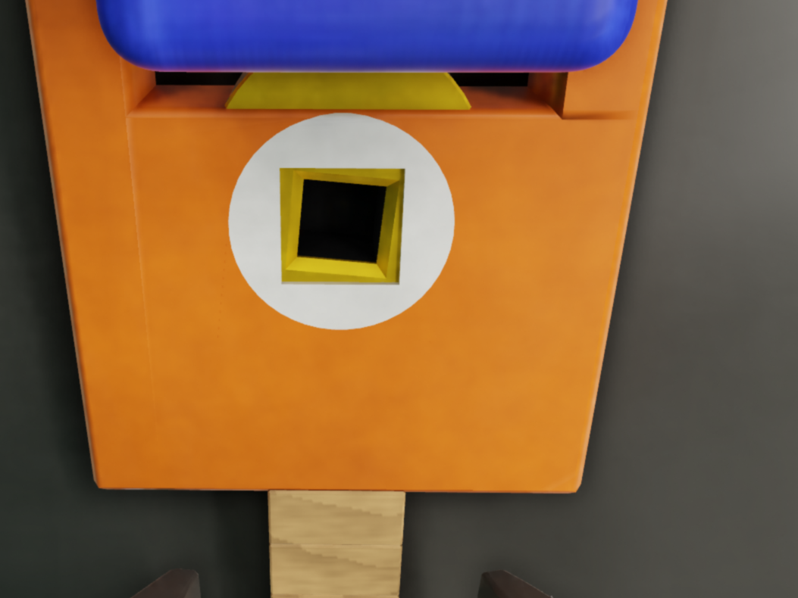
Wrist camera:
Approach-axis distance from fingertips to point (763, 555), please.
Around 13 mm.
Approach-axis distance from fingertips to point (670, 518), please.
Around 13 mm.
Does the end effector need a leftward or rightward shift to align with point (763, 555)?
Right.
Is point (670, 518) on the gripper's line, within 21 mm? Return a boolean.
False
